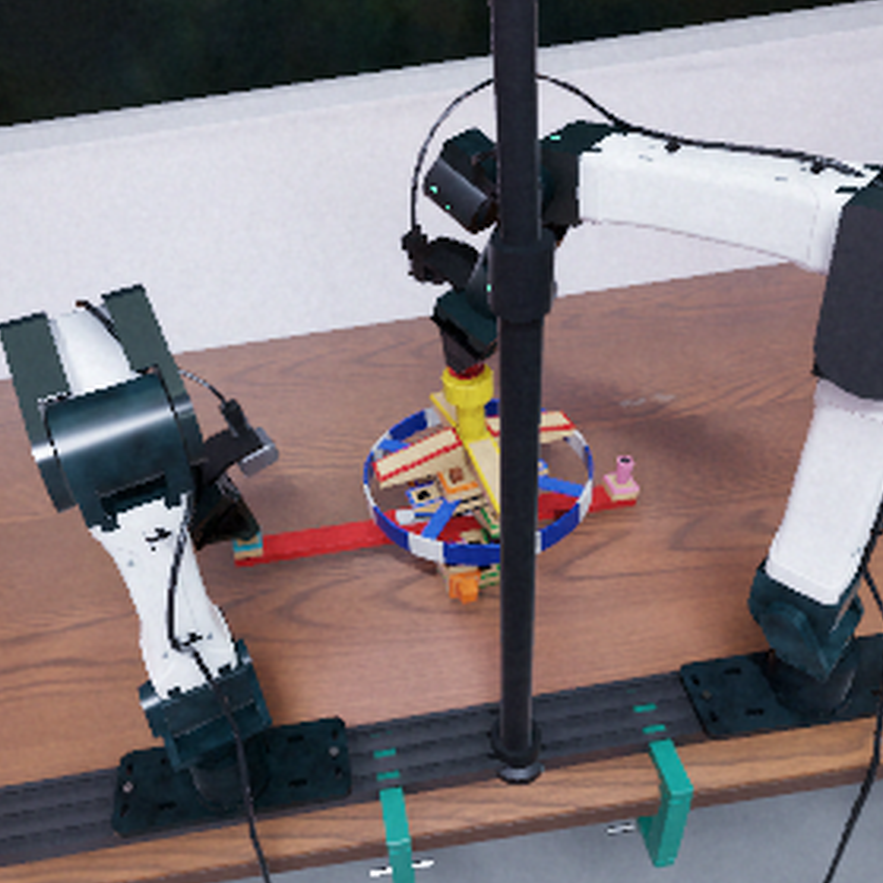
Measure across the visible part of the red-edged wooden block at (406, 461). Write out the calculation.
Actual size ≈ 9.9 cm
Edge pixels: (373, 473), (461, 444)
Apparent size = sqrt((461 - 373)^2 + (473 - 444)^2) = 93 px
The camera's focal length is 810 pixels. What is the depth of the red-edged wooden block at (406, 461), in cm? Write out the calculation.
Distance = focal length * actual size / apparent size = 810 * 9.9 / 93 = 86.2 cm
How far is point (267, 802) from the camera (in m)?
0.67
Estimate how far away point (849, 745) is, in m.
0.70
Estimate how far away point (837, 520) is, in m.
0.58
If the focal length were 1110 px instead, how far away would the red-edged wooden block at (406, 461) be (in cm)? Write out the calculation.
Distance = focal length * actual size / apparent size = 1110 * 9.9 / 93 = 118.2 cm
